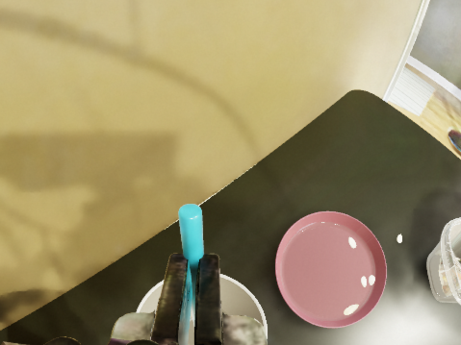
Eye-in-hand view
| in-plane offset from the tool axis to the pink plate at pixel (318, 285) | Right 16 centimeters, then down 21 centimeters |
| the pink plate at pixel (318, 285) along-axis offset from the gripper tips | 17 centimeters |
